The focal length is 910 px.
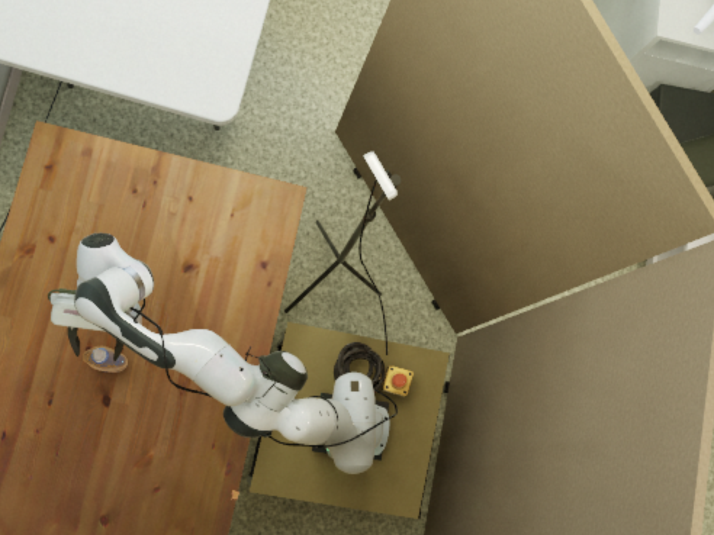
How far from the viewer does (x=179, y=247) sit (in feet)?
8.246

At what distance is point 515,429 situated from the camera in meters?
2.456

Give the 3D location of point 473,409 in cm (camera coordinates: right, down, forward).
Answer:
(37.6, 45.8, 290.6)

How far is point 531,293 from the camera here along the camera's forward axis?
249.2 centimetres

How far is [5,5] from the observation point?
2.534m

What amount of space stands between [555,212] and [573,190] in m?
0.141

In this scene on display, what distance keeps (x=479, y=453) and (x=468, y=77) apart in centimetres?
117.2

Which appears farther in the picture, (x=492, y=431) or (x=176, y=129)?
(x=176, y=129)

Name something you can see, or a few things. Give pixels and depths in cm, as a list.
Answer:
- panel (537, 445): 226.5 cm

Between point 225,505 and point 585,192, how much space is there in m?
1.244

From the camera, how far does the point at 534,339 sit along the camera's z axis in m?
2.464

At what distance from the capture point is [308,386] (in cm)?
266.6

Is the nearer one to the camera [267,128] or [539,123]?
[539,123]

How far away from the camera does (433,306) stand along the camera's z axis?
3361mm

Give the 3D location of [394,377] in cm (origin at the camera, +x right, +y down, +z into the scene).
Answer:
(10.6, 31.6, 260.0)

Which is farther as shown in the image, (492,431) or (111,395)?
(492,431)

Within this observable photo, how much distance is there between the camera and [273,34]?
3448mm

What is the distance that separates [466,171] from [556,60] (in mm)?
712
